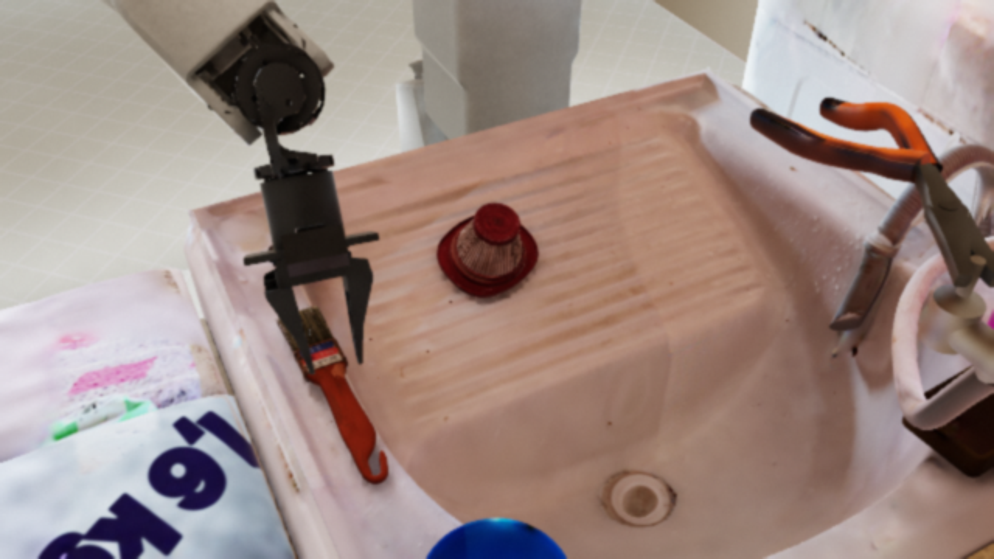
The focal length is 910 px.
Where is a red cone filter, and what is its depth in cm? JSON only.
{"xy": [503, 250], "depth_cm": 91.0}
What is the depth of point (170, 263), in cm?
218.8
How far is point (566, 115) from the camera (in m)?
1.069
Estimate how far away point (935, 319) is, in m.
0.511
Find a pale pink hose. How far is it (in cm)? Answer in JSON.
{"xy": [957, 396], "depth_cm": 55.8}
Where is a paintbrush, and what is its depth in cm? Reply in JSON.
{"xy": [356, 432], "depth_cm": 70.4}
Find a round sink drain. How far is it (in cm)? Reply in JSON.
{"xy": [634, 494], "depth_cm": 97.2}
